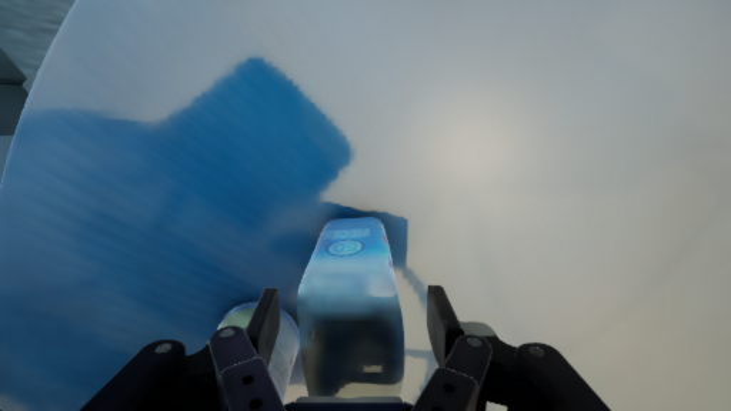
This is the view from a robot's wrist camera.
> My fingers vs point column 333, row 133: how far apart, left to right, in cm? Number only. Count right as positive.
-1.3
> In tool terms, how much left/right and up/down until the tool tip points at point column 723, row 363, in cm? Number only. Positive means right and down.
[25.8, 8.5]
> Tell me how much farther the gripper must advance to line up with point column 333, row 133. I need it in cm. Number only.
5.7
> Robot, how far forward along the gripper's pointing direction is point column 177, row 181 from your fingertips, in cm? Number only.
5.8
> Where's point column 177, row 181 relative to the claw, left or right?
left
> Determine the vertical component, in the gripper camera image, of point column 333, row 133's offset from the gripper's pointing line. I need it in cm. Number only. Count down as positive.
-7.5
